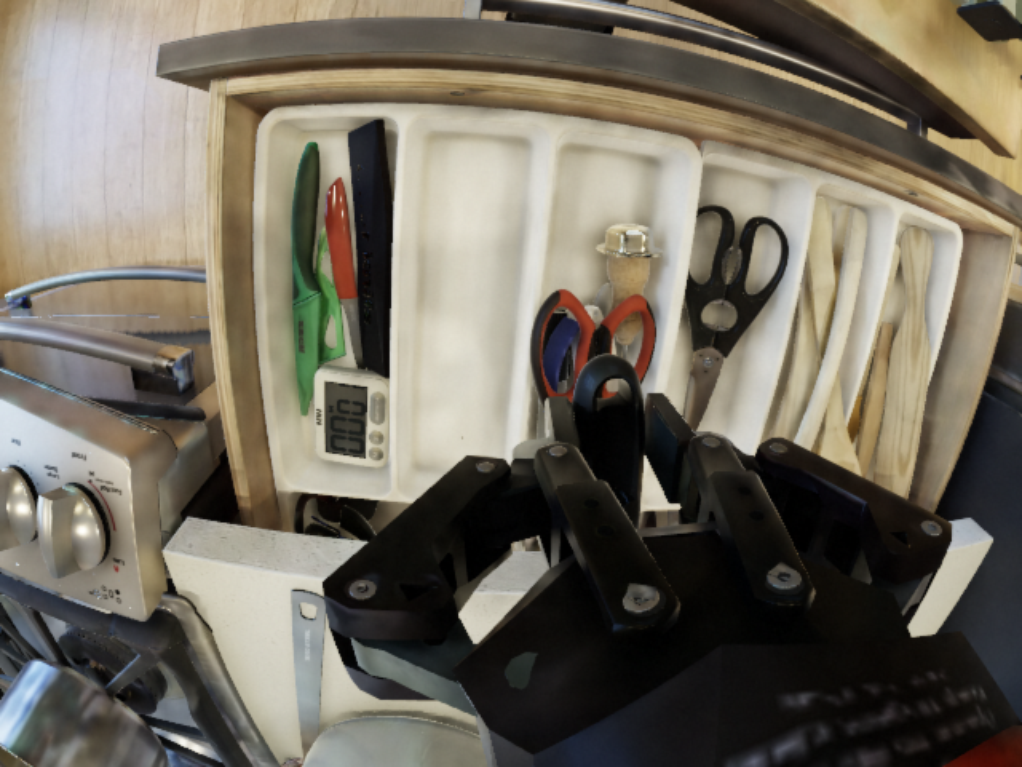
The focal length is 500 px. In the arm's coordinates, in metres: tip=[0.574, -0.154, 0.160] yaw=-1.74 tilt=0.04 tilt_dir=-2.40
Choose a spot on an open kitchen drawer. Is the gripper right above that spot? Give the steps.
Open kitchen drawer: at (425, 61)
Where the gripper would land: (552, 313)
Gap right in the picture ~ -0.066 m
Gap up in the picture ~ 0.149 m
Picture right, in the arm's axes = (cos(yaw), sin(yaw)) = (cos(-1.74), sin(-1.74)) = (-0.168, -0.986)
Picture up, in the arm's axes = (-sin(yaw), cos(yaw)) = (0.986, -0.168)
Move = gap right * picture right + gap up * picture up = -0.066 * (-0.168, -0.986) + 0.149 * (0.986, -0.168) = (0.158, 0.040) m
New position = tip + move = (0.574, -0.154) + (0.158, 0.040) = (0.732, -0.114) m
Distance to move = sqrt(0.158**2 + 0.040**2) = 0.163 m
Lined up (within 0.02 m)? 0.163 >= 0.02, so no
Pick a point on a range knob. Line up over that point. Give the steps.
Range knob: at (66, 516)
Where the gripper would land: (552, 313)
Gap right in the picture ~ -0.290 m
Gap up in the picture ~ -0.060 m
Picture right, in the arm's axes = (cos(yaw), sin(yaw)) = (cos(-1.74), sin(-1.74)) = (-0.168, -0.986)
Picture up, in the arm's axes = (-sin(yaw), cos(yaw)) = (0.986, -0.168)
Move = gap right * picture right + gap up * picture up = -0.290 * (-0.168, -0.986) + (-0.060) * (0.986, -0.168) = (-0.010, 0.296) m
New position = tip + move = (0.574, -0.154) + (-0.010, 0.296) = (0.564, 0.142) m
Distance to move = sqrt((-0.010)**2 + 0.296**2) = 0.296 m
Already lined up (within 0.02 m)? 0.296 >= 0.02, so no
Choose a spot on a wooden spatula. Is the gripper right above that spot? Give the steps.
Wooden spatula: at (896, 405)
Where the gripper would land: (552, 313)
Gap right in the picture ~ 0.334 m
Gap up in the picture ~ -0.094 m
Picture right, in the arm's axes = (cos(yaw), sin(yaw)) = (cos(-1.74), sin(-1.74)) = (-0.168, -0.986)
Picture up, in the arm's axes = (-sin(yaw), cos(yaw)) = (0.986, -0.168)
Move = gap right * picture right + gap up * picture up = 0.334 * (-0.168, -0.986) + (-0.094) * (0.986, -0.168) = (-0.149, -0.314) m
New position = tip + move = (0.574, -0.154) + (-0.149, -0.314) = (0.425, -0.468) m
Distance to move = sqrt((-0.149)**2 + (-0.314)**2) = 0.348 m
Lined up (within 0.02 m)? 0.348 >= 0.02, so no
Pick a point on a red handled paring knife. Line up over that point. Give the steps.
Red handled paring knife: at (345, 256)
Where the gripper would land: (552, 313)
Gap right in the picture ~ -0.140 m
Gap up in the picture ~ 0.040 m
Picture right, in the arm's axes = (cos(yaw), sin(yaw)) = (cos(-1.74), sin(-1.74)) = (-0.168, -0.986)
Picture up, in the arm's axes = (-sin(yaw), cos(yaw)) = (0.986, -0.168)
Move = gap right * picture right + gap up * picture up = -0.140 * (-0.168, -0.986) + 0.040 * (0.986, -0.168) = (0.063, 0.131) m
New position = tip + move = (0.574, -0.154) + (0.063, 0.131) = (0.637, -0.023) m
Distance to move = sqrt(0.063**2 + 0.131**2) = 0.145 m
Already lined up (within 0.02 m)? 0.145 >= 0.02, so no
